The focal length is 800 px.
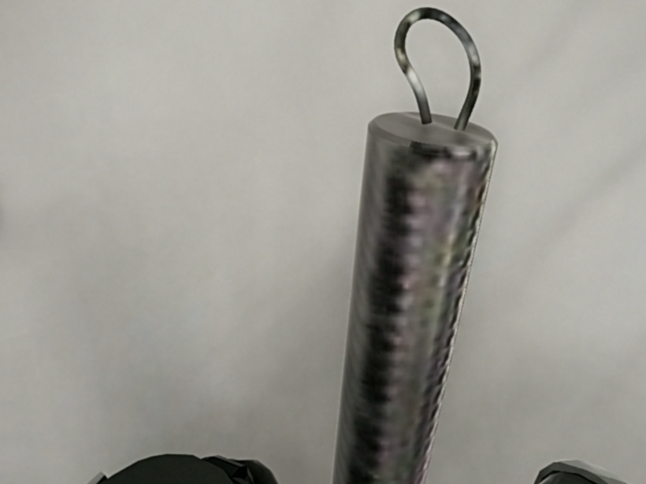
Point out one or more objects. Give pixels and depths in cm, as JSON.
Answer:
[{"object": "silver metal utensil", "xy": [414, 254], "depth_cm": 12.2}]

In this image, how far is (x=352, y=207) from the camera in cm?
19.4

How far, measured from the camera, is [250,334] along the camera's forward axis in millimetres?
195

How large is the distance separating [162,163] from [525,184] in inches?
3.66

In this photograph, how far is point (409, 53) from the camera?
18.9 centimetres

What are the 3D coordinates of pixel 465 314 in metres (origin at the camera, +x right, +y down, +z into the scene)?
(0.038, 0.019, 0.211)

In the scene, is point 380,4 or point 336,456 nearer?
point 336,456

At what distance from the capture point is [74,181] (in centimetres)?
17.4

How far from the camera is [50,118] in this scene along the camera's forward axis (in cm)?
17.0

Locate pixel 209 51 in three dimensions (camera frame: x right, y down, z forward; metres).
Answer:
(-0.025, -0.042, 0.175)

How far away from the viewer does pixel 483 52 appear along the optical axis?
19.4 cm

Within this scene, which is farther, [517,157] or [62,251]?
[517,157]

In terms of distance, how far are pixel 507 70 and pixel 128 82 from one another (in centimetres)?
9.2

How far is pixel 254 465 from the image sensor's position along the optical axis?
72 millimetres

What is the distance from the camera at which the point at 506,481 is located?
230 mm

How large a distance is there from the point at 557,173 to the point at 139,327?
0.373ft

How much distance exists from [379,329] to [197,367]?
0.08 metres

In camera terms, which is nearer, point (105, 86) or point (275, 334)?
point (105, 86)
